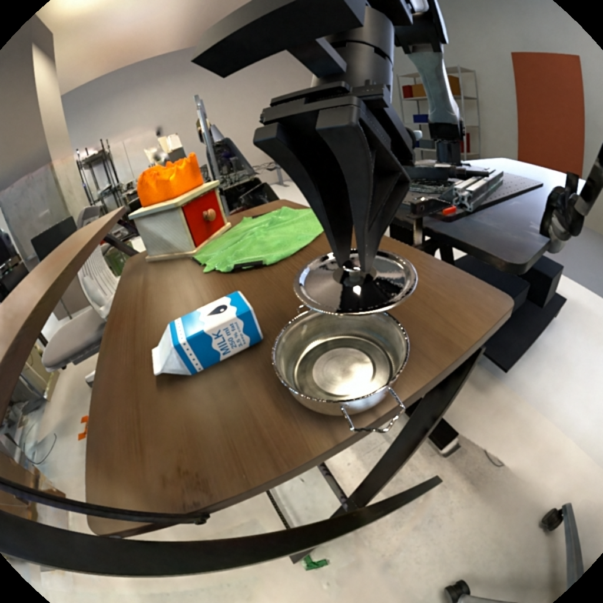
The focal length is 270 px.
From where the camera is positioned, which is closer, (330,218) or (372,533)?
(330,218)

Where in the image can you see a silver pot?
[309, 358]

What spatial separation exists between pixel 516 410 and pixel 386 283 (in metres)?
1.02

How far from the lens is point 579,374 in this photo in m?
0.72

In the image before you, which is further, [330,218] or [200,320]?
[200,320]

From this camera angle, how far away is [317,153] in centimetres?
15.8

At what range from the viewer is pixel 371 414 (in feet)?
0.56

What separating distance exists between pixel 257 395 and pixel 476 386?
1024 millimetres

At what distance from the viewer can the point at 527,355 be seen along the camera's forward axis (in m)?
0.91

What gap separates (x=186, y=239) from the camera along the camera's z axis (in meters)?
0.46

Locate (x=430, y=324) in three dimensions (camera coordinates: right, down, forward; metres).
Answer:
(0.119, 0.021, 0.229)

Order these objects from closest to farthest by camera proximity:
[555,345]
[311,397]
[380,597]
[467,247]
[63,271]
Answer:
[311,397], [63,271], [467,247], [380,597], [555,345]

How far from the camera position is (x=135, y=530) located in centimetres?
11.4

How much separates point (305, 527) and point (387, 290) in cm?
27.7

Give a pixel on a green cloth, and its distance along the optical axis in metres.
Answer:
(268, 228), 0.506 metres

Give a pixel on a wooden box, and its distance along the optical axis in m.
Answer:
[165,233], 0.462 m

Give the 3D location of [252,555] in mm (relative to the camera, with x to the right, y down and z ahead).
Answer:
(-44, 229, 165)

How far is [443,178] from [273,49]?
0.54 m

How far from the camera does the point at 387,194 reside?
0.17 metres

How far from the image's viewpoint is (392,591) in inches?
15.20
